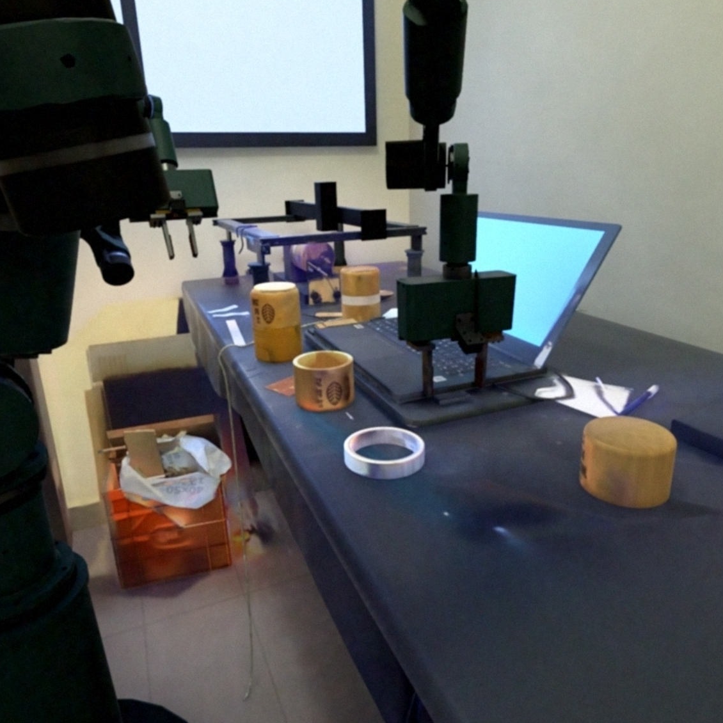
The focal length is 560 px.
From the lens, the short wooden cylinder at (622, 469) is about 55 cm away.
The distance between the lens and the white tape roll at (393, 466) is 62 cm.
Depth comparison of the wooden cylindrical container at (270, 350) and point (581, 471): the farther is the wooden cylindrical container at (270, 350).
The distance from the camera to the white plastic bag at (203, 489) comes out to 158 cm.
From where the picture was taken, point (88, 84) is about 24 cm away.
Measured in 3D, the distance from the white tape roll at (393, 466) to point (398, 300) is 21 cm.
